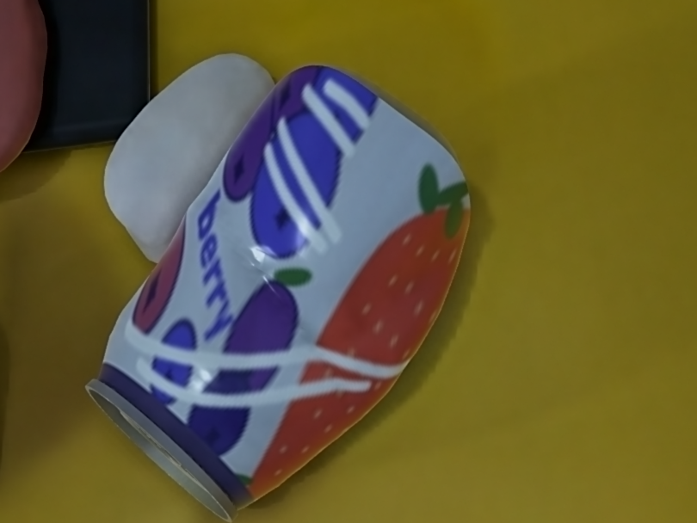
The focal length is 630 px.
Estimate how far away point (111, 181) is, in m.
0.206
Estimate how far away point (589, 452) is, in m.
0.193
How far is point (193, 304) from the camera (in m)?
0.157
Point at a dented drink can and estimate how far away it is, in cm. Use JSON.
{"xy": [235, 353], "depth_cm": 15.2}
